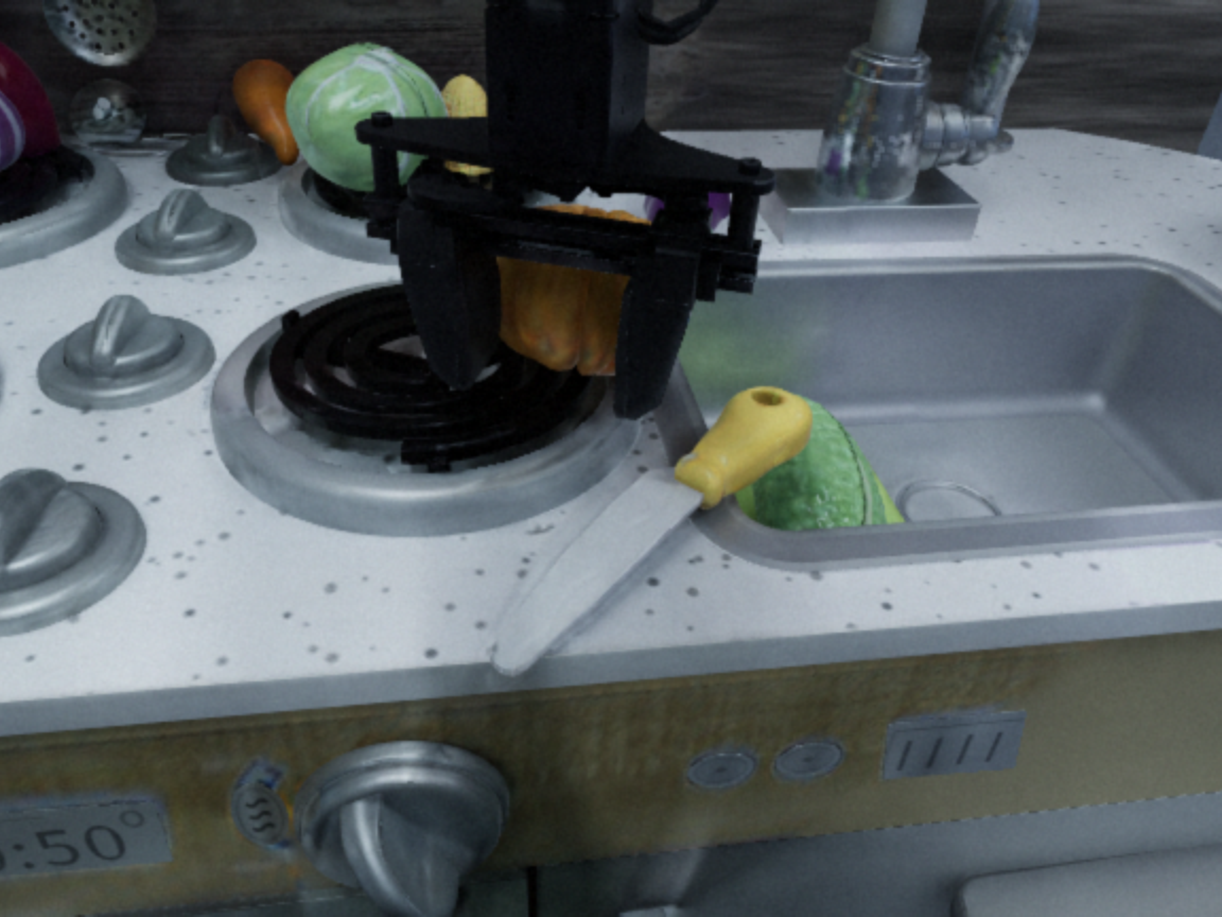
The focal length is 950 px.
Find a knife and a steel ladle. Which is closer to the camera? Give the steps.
Knife: at (726, 453), depth ≈ 26.5 cm
Steel ladle: at (117, 124), depth ≈ 47.8 cm
Comparison: 26.5 < 47.8
Closer: knife
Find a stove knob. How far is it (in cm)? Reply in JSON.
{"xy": [105, 342], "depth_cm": 29.8}
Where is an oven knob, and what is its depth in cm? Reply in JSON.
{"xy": [395, 843], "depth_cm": 23.6}
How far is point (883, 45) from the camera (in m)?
0.393
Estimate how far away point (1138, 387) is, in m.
0.421
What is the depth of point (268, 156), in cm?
46.9
